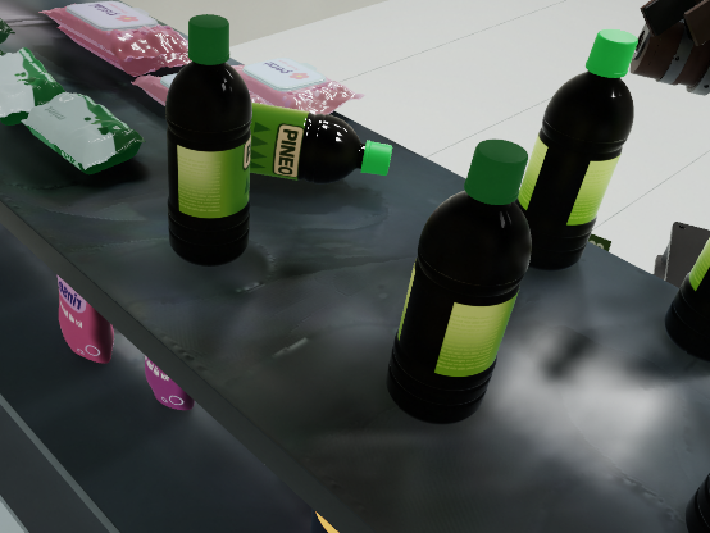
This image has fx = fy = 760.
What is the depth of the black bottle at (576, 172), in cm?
58.8
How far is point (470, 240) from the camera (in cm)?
42.2
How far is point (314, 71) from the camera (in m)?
0.878
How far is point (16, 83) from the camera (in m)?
0.797
